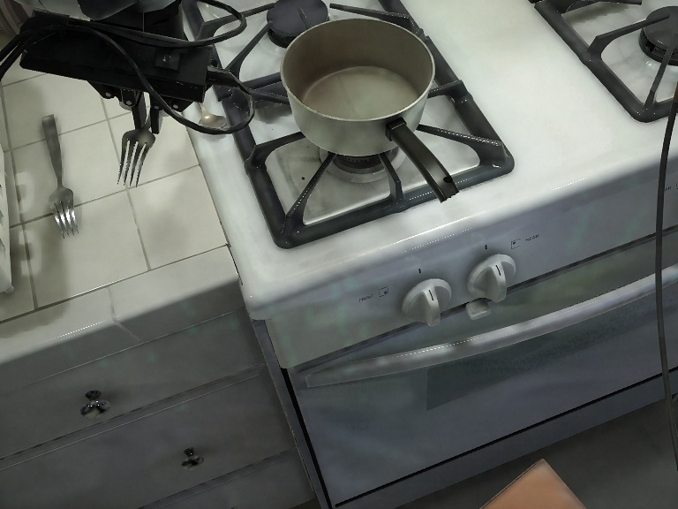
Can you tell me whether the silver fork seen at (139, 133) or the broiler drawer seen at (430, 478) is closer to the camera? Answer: the silver fork
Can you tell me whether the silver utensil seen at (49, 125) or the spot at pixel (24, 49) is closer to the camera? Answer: the spot at pixel (24, 49)
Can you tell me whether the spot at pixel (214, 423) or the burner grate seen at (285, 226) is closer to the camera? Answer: the burner grate seen at (285, 226)
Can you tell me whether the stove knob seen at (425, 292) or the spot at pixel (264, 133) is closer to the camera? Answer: the stove knob seen at (425, 292)
